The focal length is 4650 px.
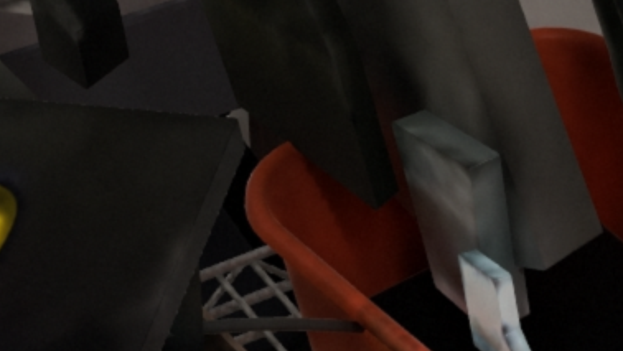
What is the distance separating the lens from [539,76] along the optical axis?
2.094 m

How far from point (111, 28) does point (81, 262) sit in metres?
0.212

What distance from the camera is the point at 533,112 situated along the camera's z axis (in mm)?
2083

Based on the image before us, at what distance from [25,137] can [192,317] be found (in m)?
0.108

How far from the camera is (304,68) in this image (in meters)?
2.121

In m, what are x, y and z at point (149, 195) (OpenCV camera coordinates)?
(-0.070, 0.009, 2.010)

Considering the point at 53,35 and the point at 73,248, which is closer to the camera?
the point at 73,248

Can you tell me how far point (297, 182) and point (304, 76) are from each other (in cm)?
6.7

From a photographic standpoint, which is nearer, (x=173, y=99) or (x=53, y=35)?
(x=53, y=35)

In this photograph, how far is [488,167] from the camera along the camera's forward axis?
2.058 metres

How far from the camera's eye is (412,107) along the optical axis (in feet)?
7.004

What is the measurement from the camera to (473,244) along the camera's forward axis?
2.069 meters

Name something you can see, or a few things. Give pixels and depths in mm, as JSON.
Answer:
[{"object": "dark rectangular block", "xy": [271, 27], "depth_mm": 2141}, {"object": "small black case", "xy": [83, 2], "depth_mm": 2169}, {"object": "flat black box", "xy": [74, 307], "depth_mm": 1975}]

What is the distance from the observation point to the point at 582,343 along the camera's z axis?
7.042ft

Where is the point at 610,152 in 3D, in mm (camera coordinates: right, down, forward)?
(144, -11, 2234)

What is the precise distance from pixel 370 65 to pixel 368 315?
0.478ft

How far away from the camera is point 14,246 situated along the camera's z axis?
2004 millimetres

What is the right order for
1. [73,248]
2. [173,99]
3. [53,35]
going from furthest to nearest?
1. [173,99]
2. [53,35]
3. [73,248]
